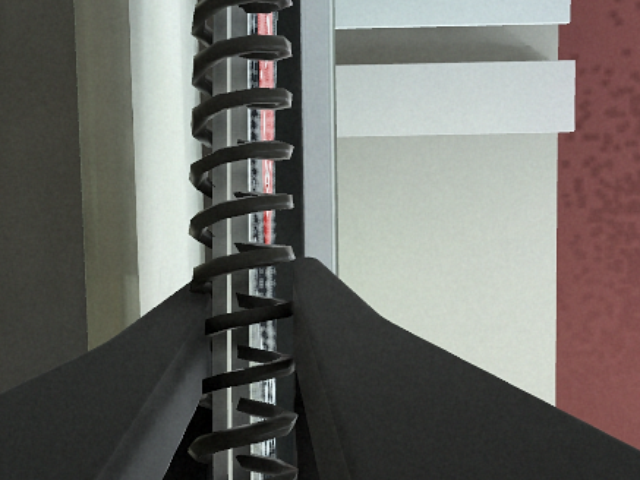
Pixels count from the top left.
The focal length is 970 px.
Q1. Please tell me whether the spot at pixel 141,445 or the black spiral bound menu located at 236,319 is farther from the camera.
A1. The black spiral bound menu located at 236,319

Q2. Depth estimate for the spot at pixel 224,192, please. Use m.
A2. 0.114 metres

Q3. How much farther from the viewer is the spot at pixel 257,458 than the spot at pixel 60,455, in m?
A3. 0.049 metres

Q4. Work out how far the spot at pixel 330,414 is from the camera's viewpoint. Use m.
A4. 0.064 metres

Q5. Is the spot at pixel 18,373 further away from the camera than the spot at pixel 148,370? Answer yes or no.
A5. Yes

